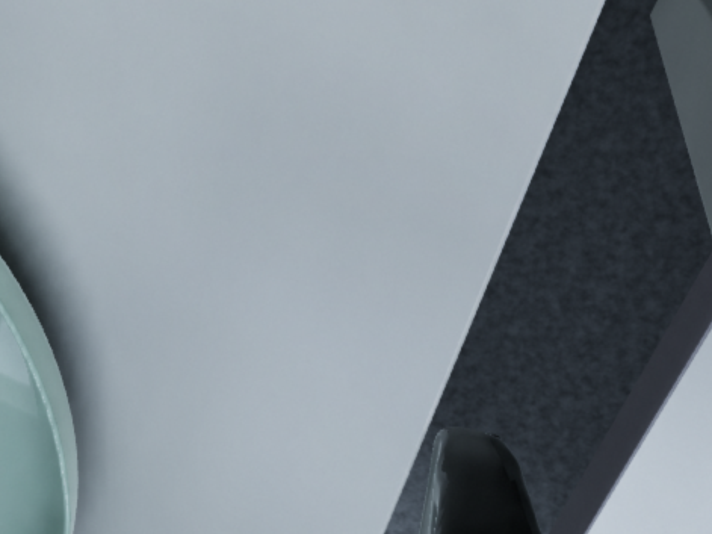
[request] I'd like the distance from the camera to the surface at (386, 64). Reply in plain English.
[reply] 18.8 centimeters, roughly.
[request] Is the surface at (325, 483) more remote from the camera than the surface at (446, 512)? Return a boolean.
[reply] True
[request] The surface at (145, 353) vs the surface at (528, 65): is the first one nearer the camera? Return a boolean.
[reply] False
